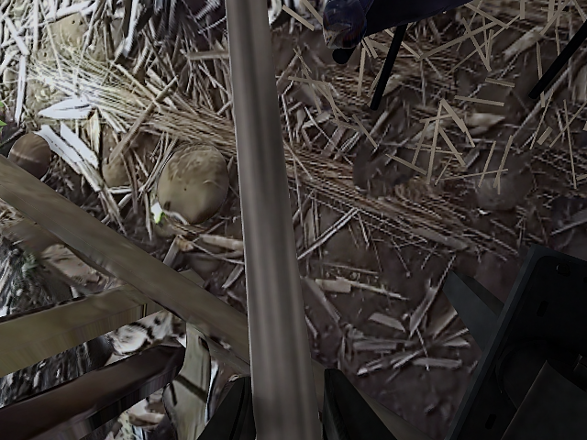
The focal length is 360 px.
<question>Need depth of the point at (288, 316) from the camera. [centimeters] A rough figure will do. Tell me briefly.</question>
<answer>About 8 centimeters.</answer>
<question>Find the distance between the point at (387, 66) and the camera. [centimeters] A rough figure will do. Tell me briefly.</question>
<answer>Estimated at 61 centimeters.</answer>
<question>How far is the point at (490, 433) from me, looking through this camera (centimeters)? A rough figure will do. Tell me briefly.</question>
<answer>Looks like 32 centimeters.</answer>
